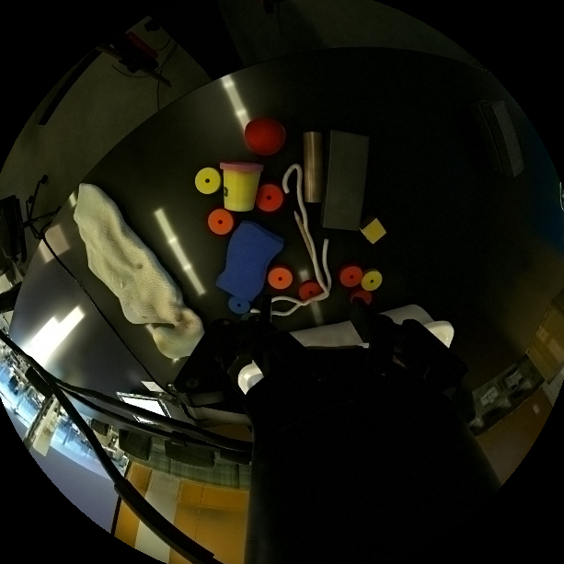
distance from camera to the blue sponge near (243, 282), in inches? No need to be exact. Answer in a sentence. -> In camera coordinates, the blue sponge near (243, 282) has a depth of 12 in.
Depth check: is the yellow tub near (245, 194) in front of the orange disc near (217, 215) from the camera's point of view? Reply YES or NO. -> YES
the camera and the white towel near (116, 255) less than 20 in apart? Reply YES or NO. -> YES
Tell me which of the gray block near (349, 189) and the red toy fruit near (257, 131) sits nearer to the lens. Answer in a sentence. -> Between the gray block near (349, 189) and the red toy fruit near (257, 131), the one more in the foreground is the red toy fruit.
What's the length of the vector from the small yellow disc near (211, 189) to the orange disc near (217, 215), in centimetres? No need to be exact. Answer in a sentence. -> The estimated distance from the orange disc near (217, 215) to the small yellow disc near (211, 189) is 4 cm.
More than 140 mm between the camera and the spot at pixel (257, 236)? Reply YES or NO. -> YES
